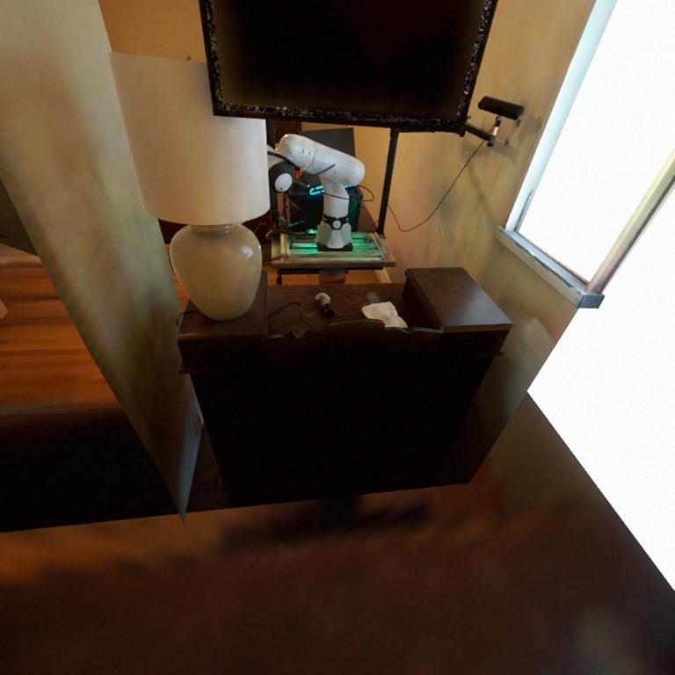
What's the depth of the cream lamp at (228, 175) in this frame?

0.69 m

Tell me the distance between the cream lamp at (228, 175) and the spot at (378, 320).

0.52 m

Range to the spot at (303, 375)?

1.08 m

what's the real distance the spot at (436, 474) to the spot at (395, 469)

0.23 m

How much distance separates the camera from the spot at (250, 344)?

0.96 m

which one is more distant the spot at (436, 474) or the spot at (378, 320)

the spot at (436, 474)

I'd like the distance from the camera to the spot at (345, 440).

1.35 m

